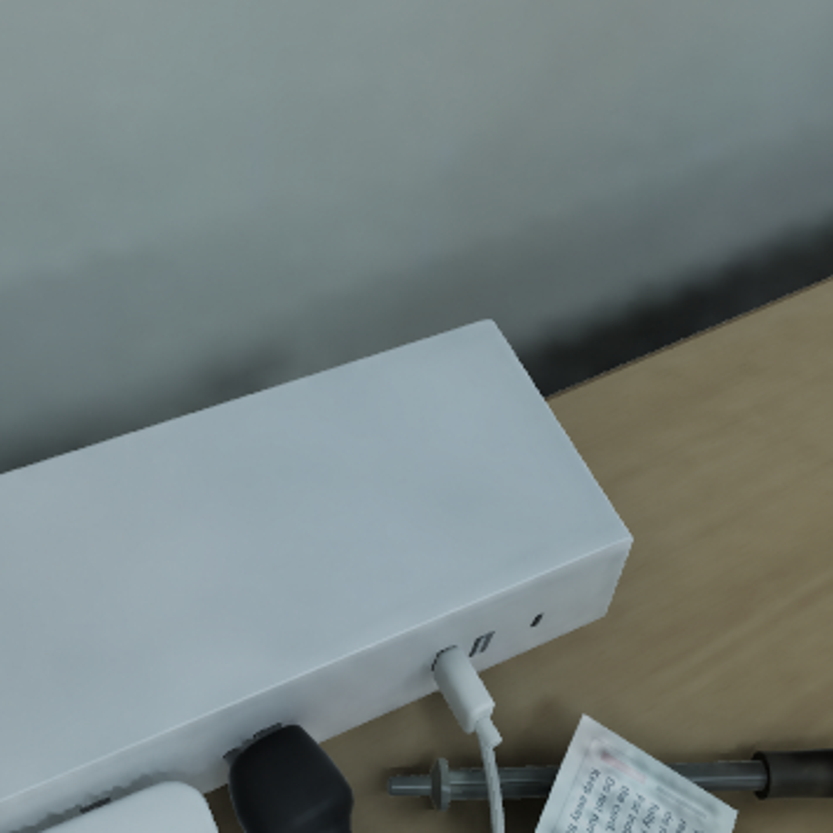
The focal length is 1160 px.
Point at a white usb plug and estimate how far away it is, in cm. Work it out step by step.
Location: (468, 707)
Endpoints: (440, 650), (495, 745)
Size in the image = √((495 - 440)² + (745 - 650)²) = 110 px
Real size ≈ 2.7 cm
Depth = focal length × real size / size in the image = 1160 × 2.7 / 110 = 28.5 cm
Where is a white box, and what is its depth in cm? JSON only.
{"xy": [64, 693], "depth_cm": 24.5}
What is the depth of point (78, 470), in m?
0.271
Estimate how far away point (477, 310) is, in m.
0.522
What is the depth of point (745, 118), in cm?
51.0
